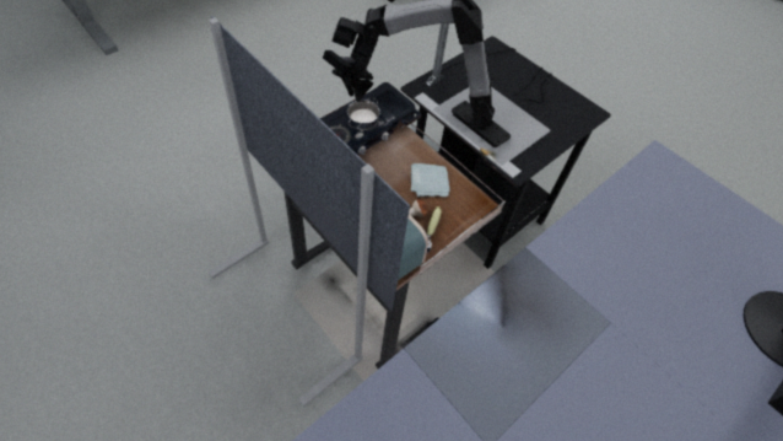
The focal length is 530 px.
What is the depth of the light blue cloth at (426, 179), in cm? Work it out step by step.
True span ≈ 10.6 cm
Edges: (411, 179), (447, 179)
Apparent span = 447 - 411 = 36 px
Distance = focal length · true span / apparent span = 530 · 10.6 / 36 = 156.1 cm
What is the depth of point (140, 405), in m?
1.775
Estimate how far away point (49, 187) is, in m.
2.315
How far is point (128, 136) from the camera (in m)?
2.513
